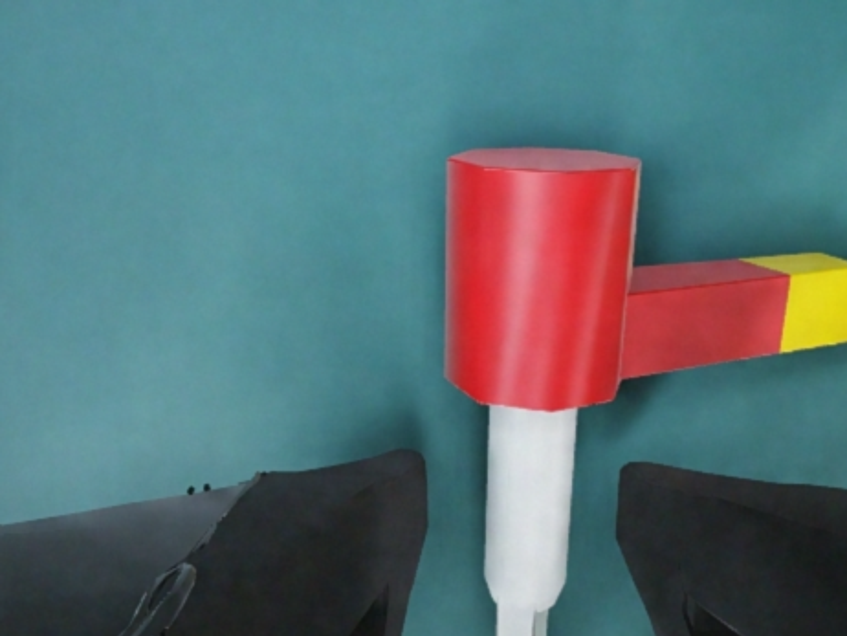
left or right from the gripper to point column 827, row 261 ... Right.
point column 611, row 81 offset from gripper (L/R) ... 0.010 m to the right.
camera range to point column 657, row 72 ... 0.102 m.
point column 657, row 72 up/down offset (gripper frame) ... 0.046 m up.
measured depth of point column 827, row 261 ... 0.110 m.
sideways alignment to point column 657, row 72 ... 0.016 m to the right.
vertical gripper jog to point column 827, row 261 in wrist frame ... 0.023 m up.
